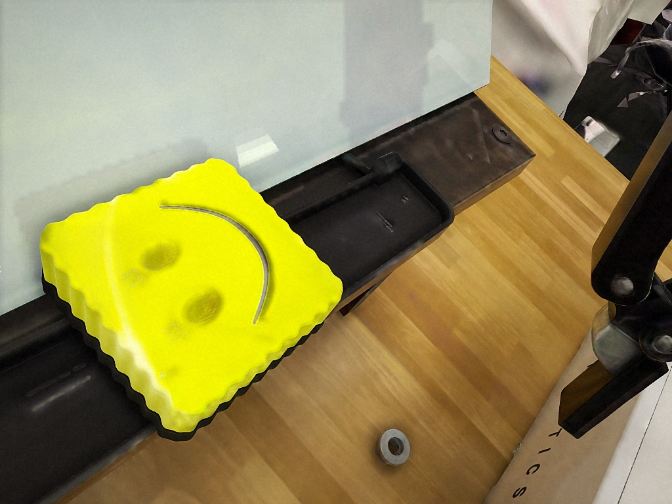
Which is closer: the gray nut seen at x=399, y=444, the yellow block seen at x=220, y=320? -> yellow block
Which is closer: the surface at x=3, y=126, the surface at x=513, y=481? -> surface at x=3, y=126
Which is closer: the surface at x=57, y=193, the surface at x=569, y=462? -> surface at x=57, y=193
Checking: how far is the surface at x=60, y=226 from my camera right now in centimetres? No need to be exact. Number only. -> 10
